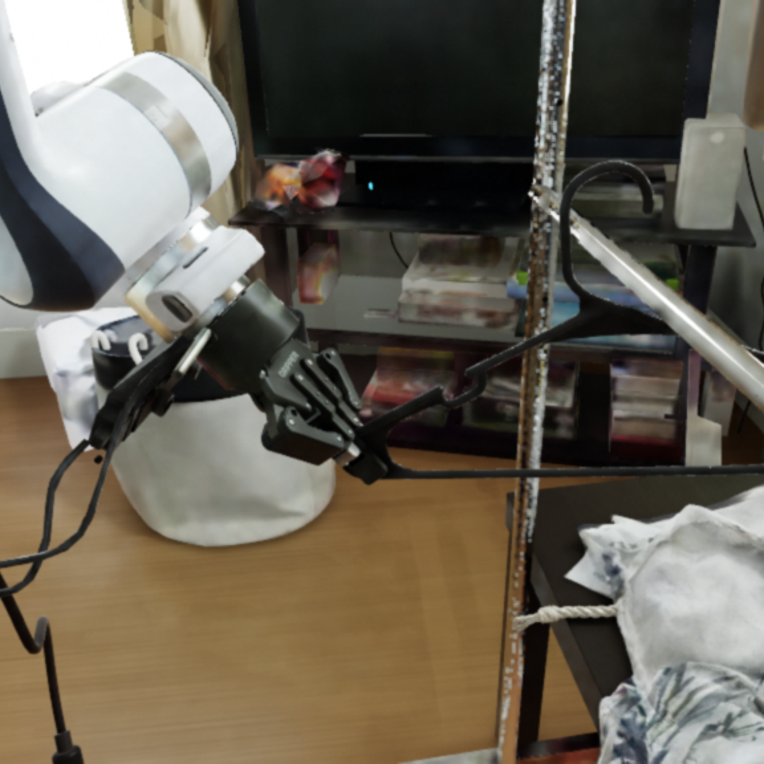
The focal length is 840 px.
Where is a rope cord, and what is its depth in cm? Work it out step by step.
Position in the image: (596, 613)
Edges: (513, 621), (618, 606)
Size in pixels = √((618 - 513)² + (621 - 606)²) = 106 px
True size ≈ 10.8 cm
Depth = focal length · true size / size in pixels = 840 · 10.8 / 106 = 85.6 cm
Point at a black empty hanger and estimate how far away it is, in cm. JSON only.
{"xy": [617, 321], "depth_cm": 55.4}
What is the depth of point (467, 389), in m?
1.947
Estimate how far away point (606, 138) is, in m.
1.691
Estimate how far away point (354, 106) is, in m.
1.840
